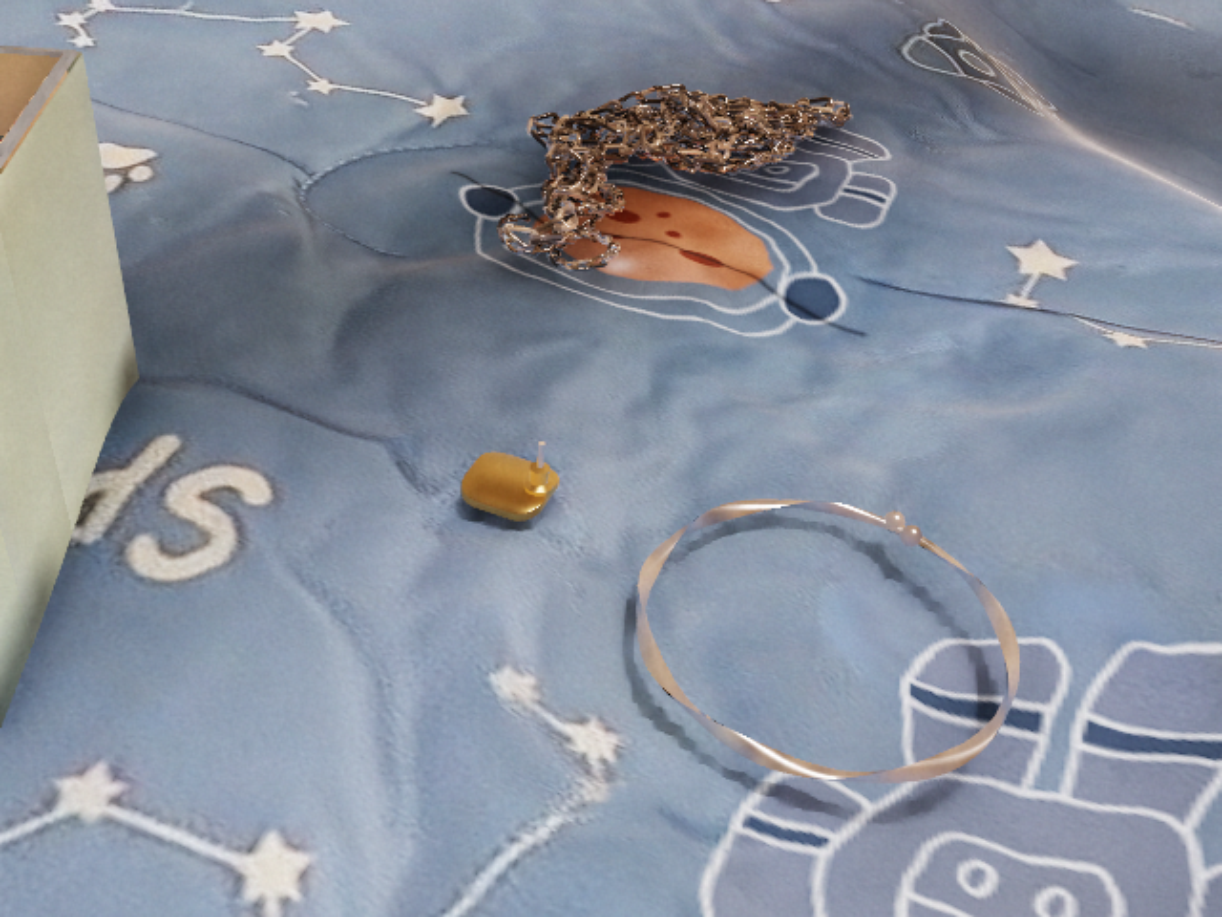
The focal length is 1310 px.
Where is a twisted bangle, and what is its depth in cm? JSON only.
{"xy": [791, 767], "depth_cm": 16.1}
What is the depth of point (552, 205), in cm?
26.1
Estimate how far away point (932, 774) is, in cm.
16.3
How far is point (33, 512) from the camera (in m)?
0.167
